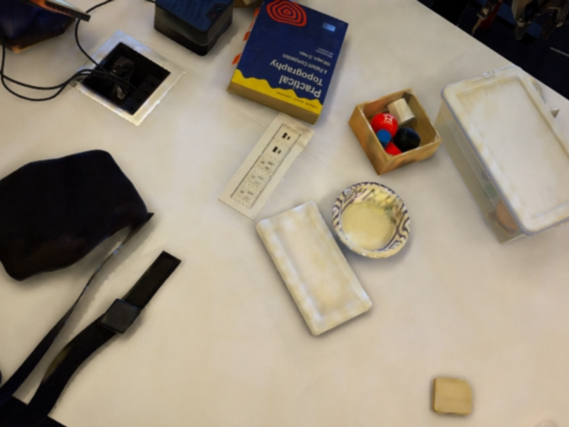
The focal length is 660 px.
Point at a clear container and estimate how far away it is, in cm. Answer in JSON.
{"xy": [497, 213], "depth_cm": 125.8}
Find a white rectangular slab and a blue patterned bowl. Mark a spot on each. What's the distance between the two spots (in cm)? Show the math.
White rectangular slab: pixel (293, 251), depth ≈ 117.3 cm
Blue patterned bowl: pixel (367, 221), depth ≈ 125.1 cm
Offset in the image plane ≈ 14.9 cm
Depth offset = 125.1 - 117.3 = 7.8 cm
Distance = √(offset in the image plane² + depth offset²) = √(14.9² + 7.8²) = 16.8 cm
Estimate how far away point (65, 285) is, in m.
1.080
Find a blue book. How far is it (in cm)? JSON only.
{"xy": [287, 30], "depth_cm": 132.8}
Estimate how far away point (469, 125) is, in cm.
124.8
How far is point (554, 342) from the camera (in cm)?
124.3
